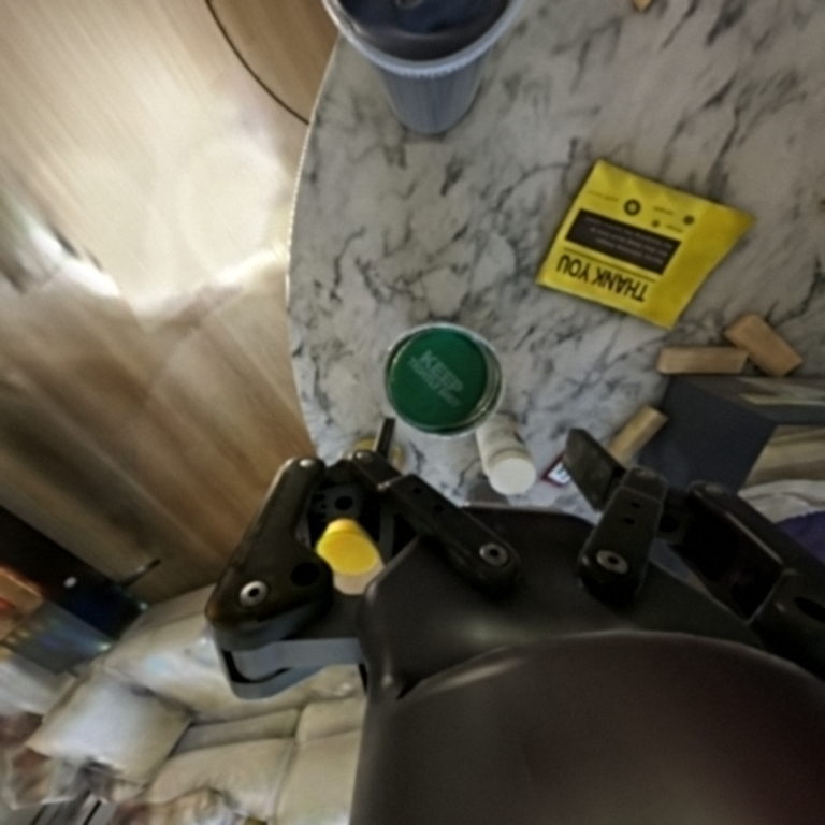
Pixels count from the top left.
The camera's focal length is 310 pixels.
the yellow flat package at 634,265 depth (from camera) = 292mm
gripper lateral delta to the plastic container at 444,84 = left by 20mm
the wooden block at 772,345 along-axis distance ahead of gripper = 179mm
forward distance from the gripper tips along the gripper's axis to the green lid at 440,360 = 89mm
